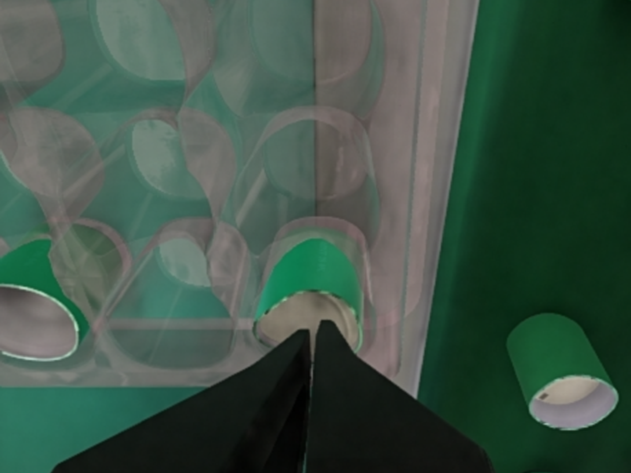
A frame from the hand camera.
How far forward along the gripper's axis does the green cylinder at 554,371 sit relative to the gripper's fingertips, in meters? 0.032
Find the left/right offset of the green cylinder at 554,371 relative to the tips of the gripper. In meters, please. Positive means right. 0.079
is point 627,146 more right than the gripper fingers Yes.
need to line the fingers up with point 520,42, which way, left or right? right
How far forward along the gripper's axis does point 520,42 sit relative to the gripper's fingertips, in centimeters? 4.6
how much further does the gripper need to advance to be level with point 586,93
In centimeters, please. 4.9
